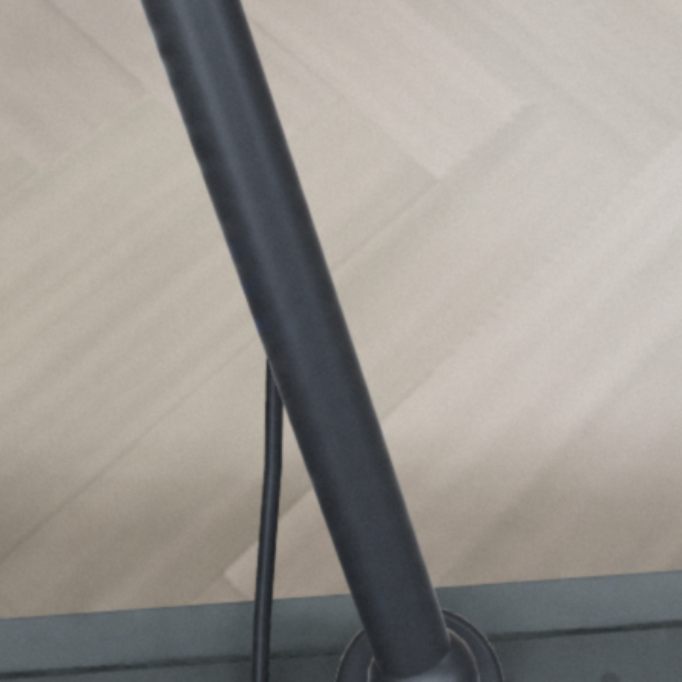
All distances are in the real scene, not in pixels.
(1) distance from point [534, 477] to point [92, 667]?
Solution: roughly 2.9 feet
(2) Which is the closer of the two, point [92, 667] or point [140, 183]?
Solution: point [92, 667]
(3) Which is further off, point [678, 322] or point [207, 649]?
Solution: point [678, 322]
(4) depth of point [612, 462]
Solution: roughly 4.2 feet
